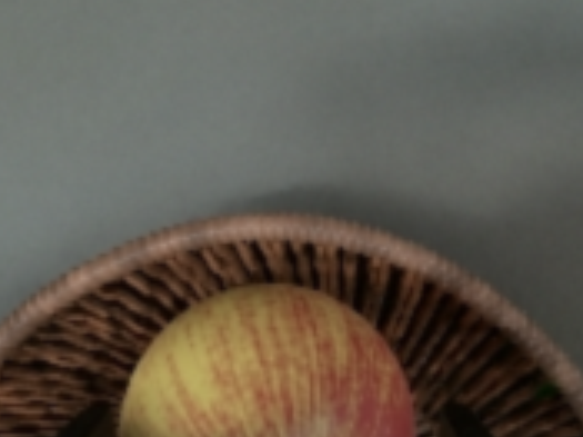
Question: Which sits further from the lens, point (x=581, y=161) or point (x=364, y=435)? Answer in a sentence.
Answer: Comparing point (x=364, y=435) with point (x=581, y=161), the object at greater depth is point (x=581, y=161).

Question: What depth does the camera see point (x=121, y=218) at? Tell me briefly.
Answer: Point (x=121, y=218) is at a depth of 17 centimetres.

Question: How far off is point (x=154, y=75) from whoever took this picture? Answer in a sentence.
Answer: From where the picture was taken, point (x=154, y=75) is about 17 centimetres away.

Question: Any idea how far point (x=271, y=235) is from point (x=581, y=161)? Answer in a sentence.
Answer: The direct distance between point (x=271, y=235) and point (x=581, y=161) works out to 10 centimetres.

Question: Please tell me the depth of point (x=148, y=21) as seen from the camera. Tell me briefly.
Answer: The depth at point (x=148, y=21) is 16 centimetres.

